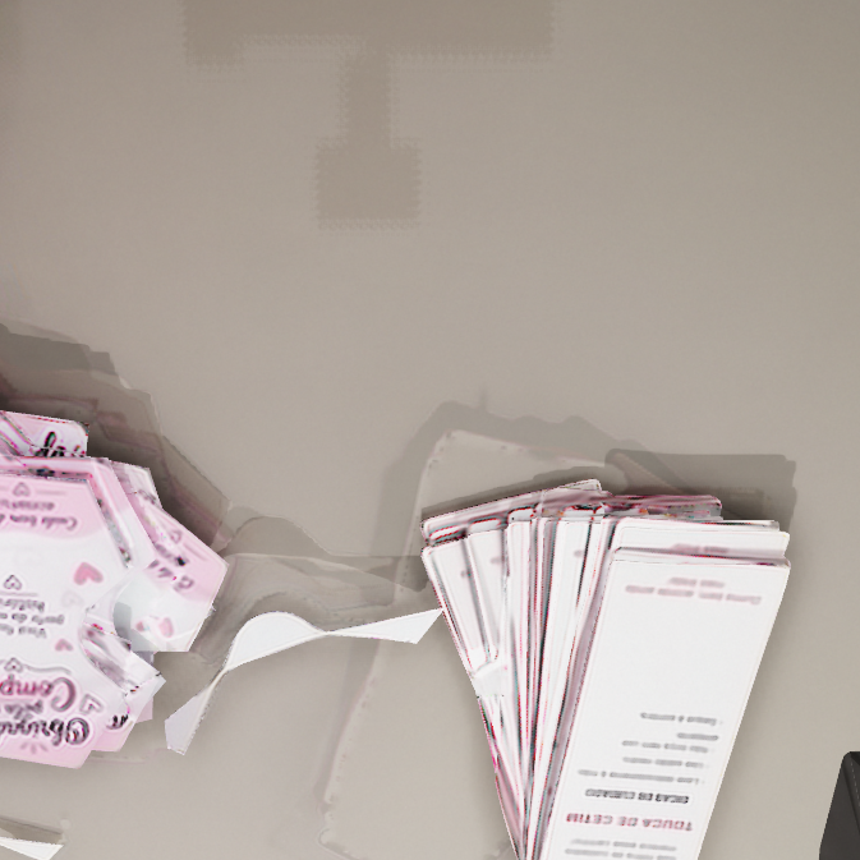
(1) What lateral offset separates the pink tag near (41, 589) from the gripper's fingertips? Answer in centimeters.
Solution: 7.5 to the left
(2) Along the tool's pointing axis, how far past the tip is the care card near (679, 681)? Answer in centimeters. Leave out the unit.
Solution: 17.9
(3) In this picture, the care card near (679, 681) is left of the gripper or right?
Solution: right
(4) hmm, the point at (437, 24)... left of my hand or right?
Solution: right
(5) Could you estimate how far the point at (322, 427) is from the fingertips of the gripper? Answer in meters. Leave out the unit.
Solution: 0.196
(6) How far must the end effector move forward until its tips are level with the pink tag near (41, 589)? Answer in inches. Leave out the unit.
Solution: 6.9
